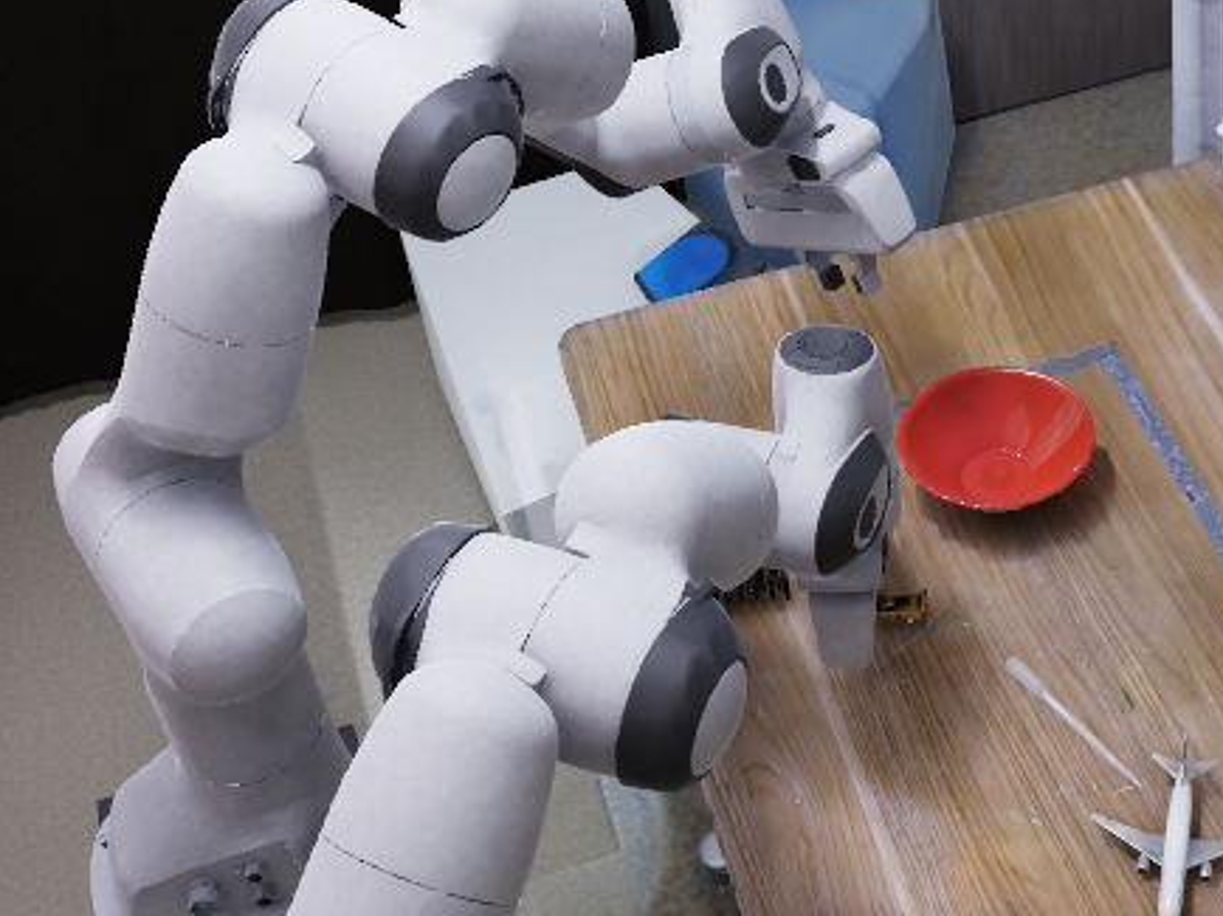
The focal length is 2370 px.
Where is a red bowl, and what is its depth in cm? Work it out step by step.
Location: (976, 429)
Endpoints: (896, 438), (1095, 438)
Apparent size = 1095 - 896 = 199 px
True size ~ 16.4 cm
Depth = focal length * true size / apparent size = 2370 * 16.4 / 199 = 195.3 cm
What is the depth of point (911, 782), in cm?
179.3
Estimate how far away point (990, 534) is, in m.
1.967
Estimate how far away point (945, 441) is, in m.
2.015
